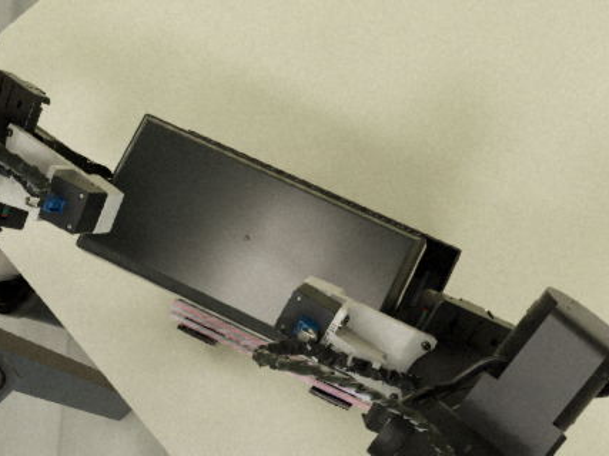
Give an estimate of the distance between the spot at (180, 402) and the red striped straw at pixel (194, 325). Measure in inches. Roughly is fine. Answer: 3 inches
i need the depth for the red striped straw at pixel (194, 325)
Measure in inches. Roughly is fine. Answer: 38 inches
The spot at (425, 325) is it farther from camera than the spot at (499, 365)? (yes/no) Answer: yes
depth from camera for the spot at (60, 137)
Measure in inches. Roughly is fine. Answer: 42 inches
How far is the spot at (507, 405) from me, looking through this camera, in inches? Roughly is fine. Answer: 23 inches
